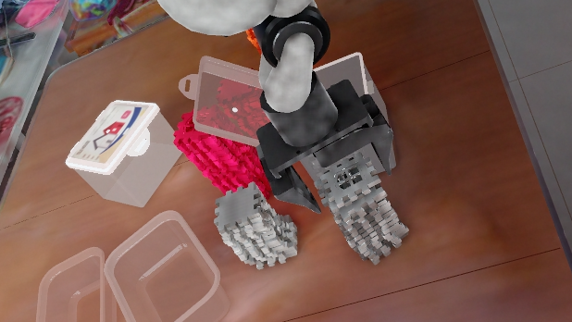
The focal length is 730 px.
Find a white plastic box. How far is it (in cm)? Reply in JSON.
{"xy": [137, 153], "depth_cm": 97.4}
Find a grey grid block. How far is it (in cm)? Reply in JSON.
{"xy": [331, 185], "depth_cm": 72.5}
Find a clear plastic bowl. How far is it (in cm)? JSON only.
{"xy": [170, 260], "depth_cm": 89.7}
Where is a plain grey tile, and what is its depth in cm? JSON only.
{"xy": [235, 207], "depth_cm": 77.2}
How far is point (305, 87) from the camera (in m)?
0.607
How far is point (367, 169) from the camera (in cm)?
71.6
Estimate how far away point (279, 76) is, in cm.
59.8
